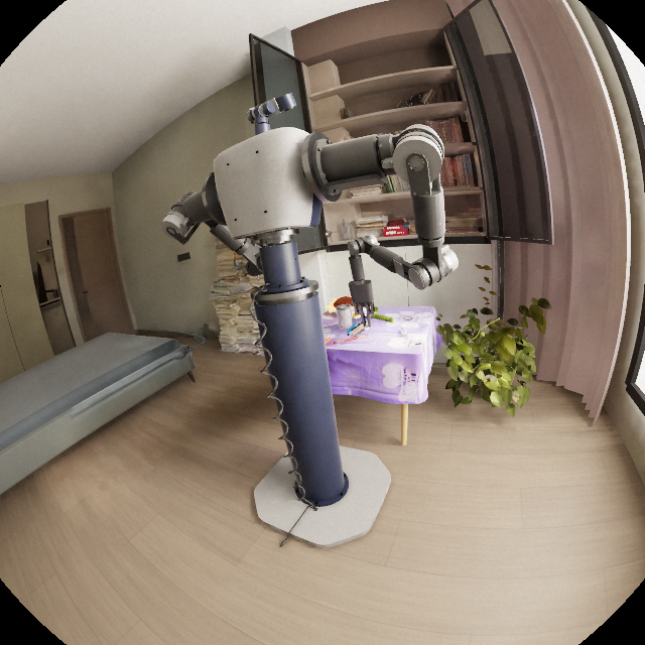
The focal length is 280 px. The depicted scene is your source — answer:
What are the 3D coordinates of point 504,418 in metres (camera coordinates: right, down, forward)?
(0.917, 0.485, 1.171)

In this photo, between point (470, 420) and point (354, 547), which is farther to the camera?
point (470, 420)

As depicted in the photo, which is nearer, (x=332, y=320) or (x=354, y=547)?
(x=354, y=547)

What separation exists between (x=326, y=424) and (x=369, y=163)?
2.311 ft

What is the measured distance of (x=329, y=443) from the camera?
0.84 m

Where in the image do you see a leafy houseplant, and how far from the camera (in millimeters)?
[501,378], 1051 millimeters

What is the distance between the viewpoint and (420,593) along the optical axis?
514mm

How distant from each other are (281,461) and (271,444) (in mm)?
169

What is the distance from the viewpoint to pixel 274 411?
1586mm

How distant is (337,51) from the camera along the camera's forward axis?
4.317 feet

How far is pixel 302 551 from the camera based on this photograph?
0.72 metres

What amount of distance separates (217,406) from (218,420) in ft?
0.56

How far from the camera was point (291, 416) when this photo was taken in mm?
785

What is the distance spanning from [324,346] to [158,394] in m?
1.77

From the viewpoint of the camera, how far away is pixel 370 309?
3.770 ft

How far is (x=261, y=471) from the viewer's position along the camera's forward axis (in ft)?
3.70

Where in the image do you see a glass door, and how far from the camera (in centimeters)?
(499, 119), 99.1 centimeters

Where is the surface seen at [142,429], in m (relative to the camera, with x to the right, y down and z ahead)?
(-1.138, 0.679, 1.457)

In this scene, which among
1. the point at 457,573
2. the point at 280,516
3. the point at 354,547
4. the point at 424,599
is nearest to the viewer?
the point at 424,599
